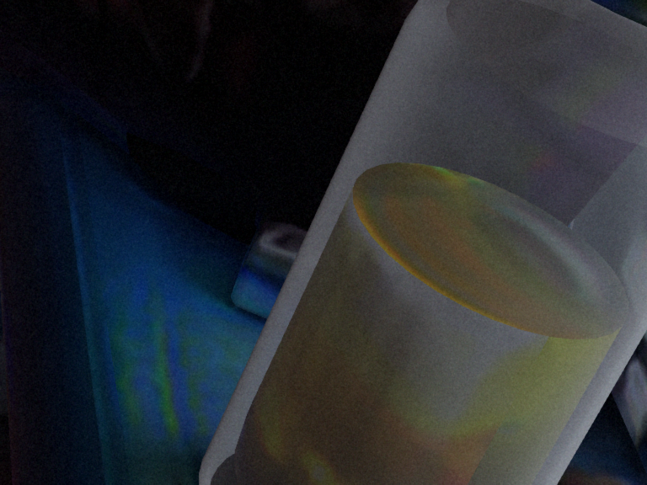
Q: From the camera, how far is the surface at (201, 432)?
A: Approx. 45.5 cm.
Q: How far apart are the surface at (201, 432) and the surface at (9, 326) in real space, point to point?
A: Approx. 7.9 cm.
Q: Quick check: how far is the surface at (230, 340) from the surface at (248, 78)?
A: Approx. 7.7 cm.
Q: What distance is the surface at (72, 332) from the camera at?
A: Approx. 47.0 cm.
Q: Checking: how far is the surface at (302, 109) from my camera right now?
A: Approx. 51.2 cm.
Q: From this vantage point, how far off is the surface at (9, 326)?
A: Approx. 50.3 cm.
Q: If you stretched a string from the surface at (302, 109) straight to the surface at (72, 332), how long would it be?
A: Approx. 9.6 cm.
